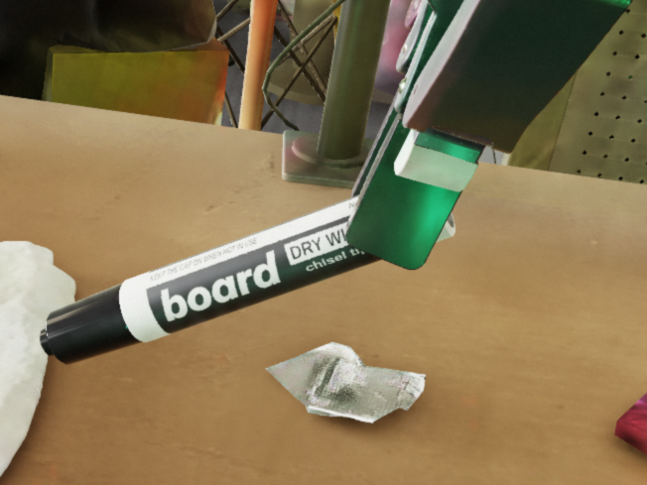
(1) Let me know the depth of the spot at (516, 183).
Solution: 83.8 cm
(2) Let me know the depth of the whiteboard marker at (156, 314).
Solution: 31.6 cm
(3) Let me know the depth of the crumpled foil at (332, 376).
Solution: 56.7 cm
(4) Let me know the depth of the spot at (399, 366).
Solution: 59.8 cm
